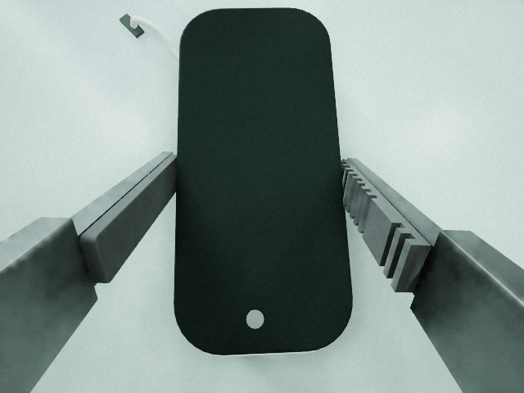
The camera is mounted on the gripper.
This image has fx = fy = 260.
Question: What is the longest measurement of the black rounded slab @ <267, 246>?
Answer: 124 mm.

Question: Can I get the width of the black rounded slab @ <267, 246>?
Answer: 57 mm.

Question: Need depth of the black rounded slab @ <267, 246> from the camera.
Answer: 86 mm.

